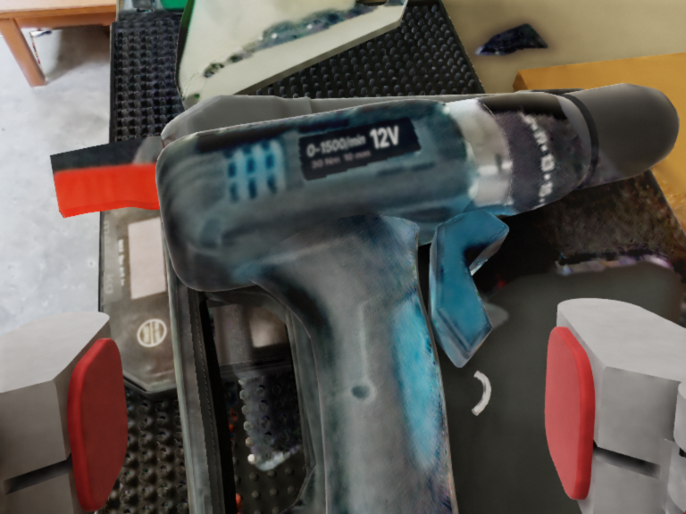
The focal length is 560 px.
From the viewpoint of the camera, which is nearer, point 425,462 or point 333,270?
point 425,462

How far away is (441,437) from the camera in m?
0.167

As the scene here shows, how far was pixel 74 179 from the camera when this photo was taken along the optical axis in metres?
0.241

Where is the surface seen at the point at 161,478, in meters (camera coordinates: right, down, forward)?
(-0.094, 0.115, 0.291)

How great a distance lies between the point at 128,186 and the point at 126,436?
13.9 cm

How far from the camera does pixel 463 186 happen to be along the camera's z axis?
20.2cm

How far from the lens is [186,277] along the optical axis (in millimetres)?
196

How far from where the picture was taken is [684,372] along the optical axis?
9.5cm

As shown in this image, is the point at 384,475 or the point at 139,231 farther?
the point at 139,231

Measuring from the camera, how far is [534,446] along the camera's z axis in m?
0.210

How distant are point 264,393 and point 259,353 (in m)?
0.030

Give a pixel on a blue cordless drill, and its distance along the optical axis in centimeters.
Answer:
(350, 216), 19.2 centimeters

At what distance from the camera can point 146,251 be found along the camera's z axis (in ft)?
1.119

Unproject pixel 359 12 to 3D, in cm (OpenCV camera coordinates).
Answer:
(0.9, -14.0, 32.2)

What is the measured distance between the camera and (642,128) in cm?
22.5

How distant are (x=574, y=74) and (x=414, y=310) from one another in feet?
1.205

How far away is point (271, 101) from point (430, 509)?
188 mm

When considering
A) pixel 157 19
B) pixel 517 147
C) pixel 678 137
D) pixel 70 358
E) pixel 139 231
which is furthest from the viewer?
pixel 157 19
